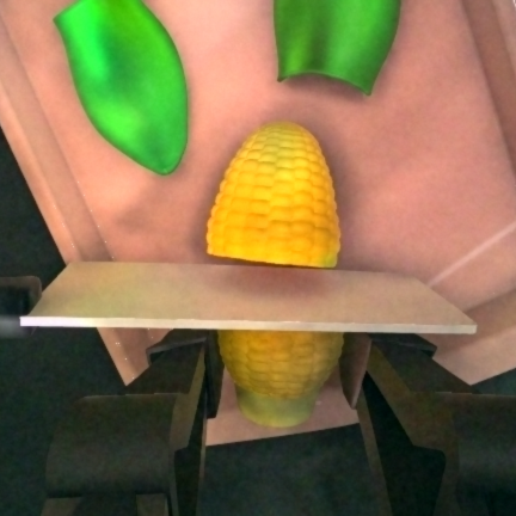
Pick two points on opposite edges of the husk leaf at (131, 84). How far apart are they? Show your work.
Physical size ≈ 3.4 cm
Opposite edges: (80, 101), (182, 68)
Apparent size = sqrt((182 - 80)^2 + (101 - 68)^2) = 107 px
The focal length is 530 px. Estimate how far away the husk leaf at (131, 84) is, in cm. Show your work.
Distance = focal length * physical size / apparent size = 530 * 3.4 / 107 = 16.8 cm
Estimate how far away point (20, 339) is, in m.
0.202
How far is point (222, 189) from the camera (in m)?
0.146
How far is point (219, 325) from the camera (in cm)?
11.7
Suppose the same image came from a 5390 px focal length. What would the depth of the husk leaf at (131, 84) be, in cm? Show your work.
Distance = focal length * physical size / apparent size = 5390 * 3.4 / 107 = 171.3 cm
